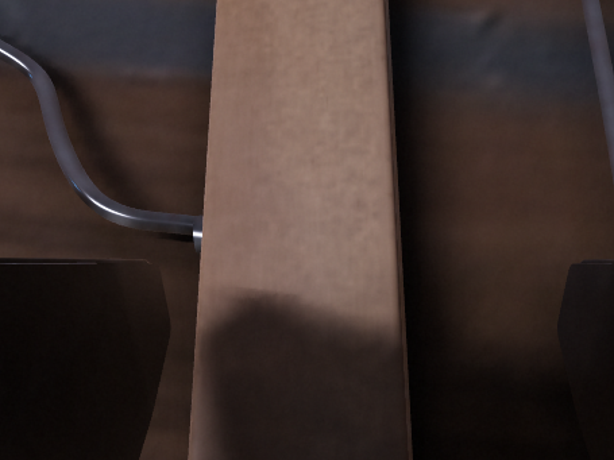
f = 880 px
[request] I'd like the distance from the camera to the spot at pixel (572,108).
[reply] 5.9 in
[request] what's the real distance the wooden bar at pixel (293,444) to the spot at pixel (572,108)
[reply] 3.1 in
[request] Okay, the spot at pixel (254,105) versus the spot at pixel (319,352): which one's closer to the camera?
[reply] The spot at pixel (319,352)
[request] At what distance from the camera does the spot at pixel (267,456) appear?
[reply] 4.4 in
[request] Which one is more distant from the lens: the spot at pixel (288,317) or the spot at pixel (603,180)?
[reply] The spot at pixel (603,180)
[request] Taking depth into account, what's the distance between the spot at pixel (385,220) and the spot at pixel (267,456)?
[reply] 1.4 in
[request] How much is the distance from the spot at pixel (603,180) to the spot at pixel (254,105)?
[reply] 2.3 in
